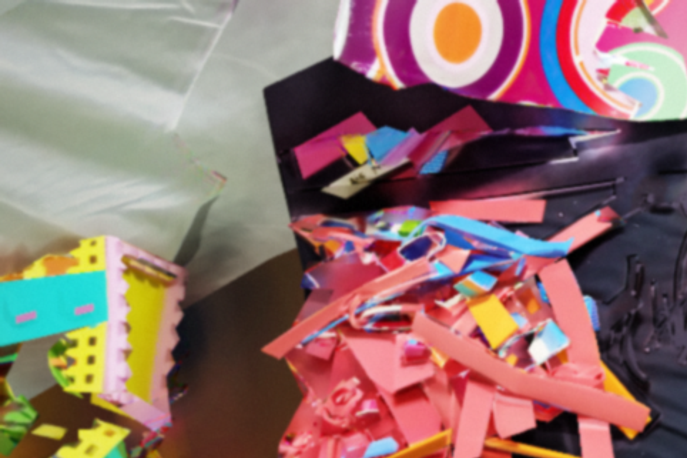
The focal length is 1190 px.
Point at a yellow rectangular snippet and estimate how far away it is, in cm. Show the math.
Position in the image: (489, 307)
Opposite edges: (481, 297), (507, 339)
Span in pixels = √((507 - 481)² + (339 - 297)²) = 49 px
Physical span ≈ 4.3 cm
Depth = focal length · physical span / span in pixels = 1190 · 4.3 / 49 = 104.4 cm
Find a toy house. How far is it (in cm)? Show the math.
Position in the image: (116, 377)
Opposite edges: (15, 281), (171, 350)
Span in pixels = √((171 - 15)² + (350 - 281)²) = 171 px
Physical span ≈ 19.8 cm
Depth = focal length · physical span / span in pixels = 1190 · 19.8 / 171 = 137.8 cm
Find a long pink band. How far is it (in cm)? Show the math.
Position in the image: (596, 403)
Opposite edges: (411, 329), (643, 425)
Span in pixels = √((643 - 411)² + (425 - 329)²) = 251 px
Physical span ≈ 21.3 cm
Depth = focal length · physical span / span in pixels = 1190 · 21.3 / 251 = 101.0 cm
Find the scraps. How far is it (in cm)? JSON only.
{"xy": [361, 130], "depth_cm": 116.2}
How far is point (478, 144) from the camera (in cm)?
110.5
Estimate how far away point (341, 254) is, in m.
1.105
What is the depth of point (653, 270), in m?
0.985
